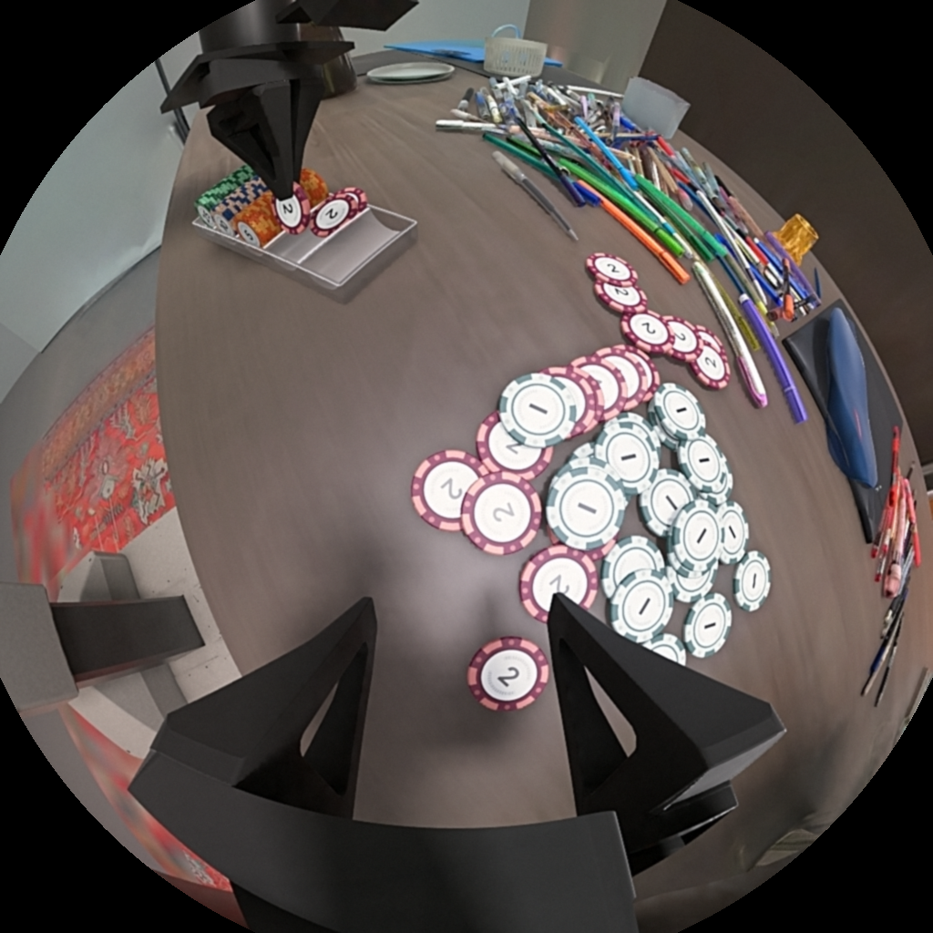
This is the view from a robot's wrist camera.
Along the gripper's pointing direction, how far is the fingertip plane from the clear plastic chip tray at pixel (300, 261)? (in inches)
5.4 in

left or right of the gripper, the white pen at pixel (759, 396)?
right

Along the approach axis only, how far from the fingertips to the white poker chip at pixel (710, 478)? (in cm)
7.3 cm

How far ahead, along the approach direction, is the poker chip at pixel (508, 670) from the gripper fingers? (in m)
0.019 m

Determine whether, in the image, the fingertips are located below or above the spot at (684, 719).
above

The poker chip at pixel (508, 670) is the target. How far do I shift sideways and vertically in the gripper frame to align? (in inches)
right 0.9 in, down 2.4 in

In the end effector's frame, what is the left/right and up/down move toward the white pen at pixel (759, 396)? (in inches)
right 8.7 in, up 2.3 in

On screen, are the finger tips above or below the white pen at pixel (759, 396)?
below

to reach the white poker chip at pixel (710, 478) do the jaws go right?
yes

